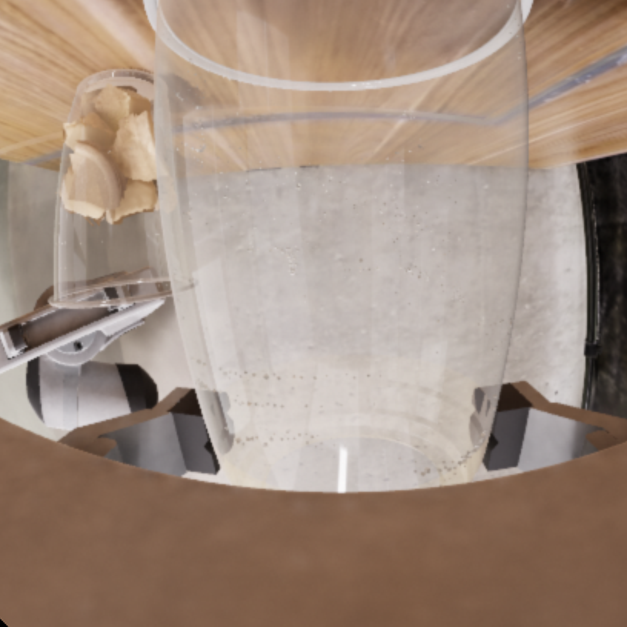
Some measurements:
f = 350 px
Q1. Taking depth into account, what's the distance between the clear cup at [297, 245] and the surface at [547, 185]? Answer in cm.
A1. 64.2

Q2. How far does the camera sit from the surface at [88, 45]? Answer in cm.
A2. 10.3

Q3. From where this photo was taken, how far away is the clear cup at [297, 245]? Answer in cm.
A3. 3.8

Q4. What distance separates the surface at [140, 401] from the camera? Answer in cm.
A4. 39.3

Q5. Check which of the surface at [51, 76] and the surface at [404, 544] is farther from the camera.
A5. surface at [51, 76]

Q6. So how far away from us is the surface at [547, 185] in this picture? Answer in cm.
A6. 48.1

